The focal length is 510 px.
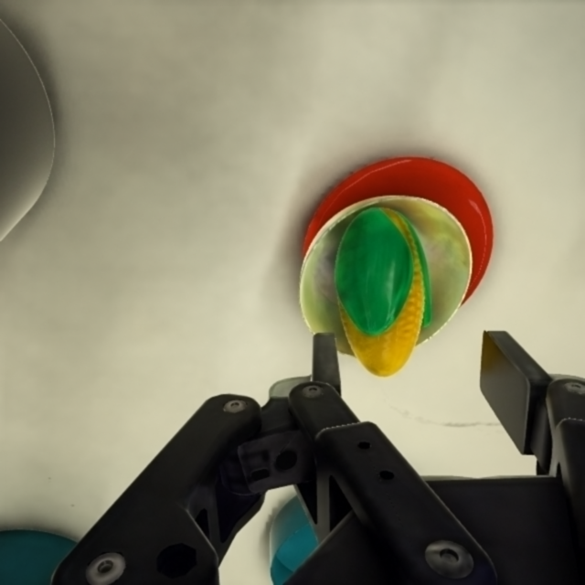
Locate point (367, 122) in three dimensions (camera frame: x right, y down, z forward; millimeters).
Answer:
(35, -78, 236)

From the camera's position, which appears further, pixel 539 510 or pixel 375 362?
pixel 375 362

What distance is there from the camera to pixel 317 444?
0.333 feet

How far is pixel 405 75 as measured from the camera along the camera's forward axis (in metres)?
0.228

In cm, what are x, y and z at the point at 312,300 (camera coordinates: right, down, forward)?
(1.0, 0.4, 24.9)

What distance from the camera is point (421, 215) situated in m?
0.241

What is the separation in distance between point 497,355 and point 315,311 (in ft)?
0.361

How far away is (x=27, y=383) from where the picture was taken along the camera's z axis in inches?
11.10

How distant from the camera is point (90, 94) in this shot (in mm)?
219

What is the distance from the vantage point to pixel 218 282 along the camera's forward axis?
0.266 m

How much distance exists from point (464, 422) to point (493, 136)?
179mm

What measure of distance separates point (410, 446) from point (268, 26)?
25.8 centimetres

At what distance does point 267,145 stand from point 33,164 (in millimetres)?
98

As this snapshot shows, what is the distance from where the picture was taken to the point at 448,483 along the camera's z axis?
0.094 metres

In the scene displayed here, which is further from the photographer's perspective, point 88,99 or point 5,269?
point 5,269

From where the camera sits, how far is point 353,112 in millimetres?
234

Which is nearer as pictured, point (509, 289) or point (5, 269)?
point (5, 269)
